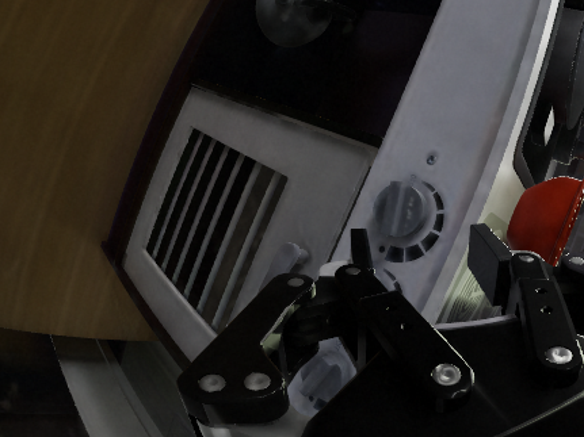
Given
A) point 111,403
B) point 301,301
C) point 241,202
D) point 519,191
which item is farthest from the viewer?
point 111,403

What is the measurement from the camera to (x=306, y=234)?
33.2 centimetres

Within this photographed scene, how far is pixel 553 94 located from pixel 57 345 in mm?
960

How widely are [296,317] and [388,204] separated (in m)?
0.16

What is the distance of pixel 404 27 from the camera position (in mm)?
599

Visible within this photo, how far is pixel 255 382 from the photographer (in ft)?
0.26

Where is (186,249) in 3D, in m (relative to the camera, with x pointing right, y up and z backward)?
(-0.128, -0.040, -0.456)

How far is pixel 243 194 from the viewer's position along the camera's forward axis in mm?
405

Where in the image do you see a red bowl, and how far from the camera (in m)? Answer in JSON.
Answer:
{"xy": [558, 203], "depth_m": 0.246}

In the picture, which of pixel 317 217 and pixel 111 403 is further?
pixel 111 403

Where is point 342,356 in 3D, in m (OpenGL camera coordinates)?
(0.036, -0.109, -0.287)

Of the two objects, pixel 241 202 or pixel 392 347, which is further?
pixel 241 202

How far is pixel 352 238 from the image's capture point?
0.15m

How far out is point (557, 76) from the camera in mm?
252

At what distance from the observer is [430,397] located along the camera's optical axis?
6.4 cm

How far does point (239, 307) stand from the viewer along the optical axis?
14.66 inches

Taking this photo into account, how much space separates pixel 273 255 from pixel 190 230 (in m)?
0.15

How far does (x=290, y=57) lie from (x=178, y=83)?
196 mm
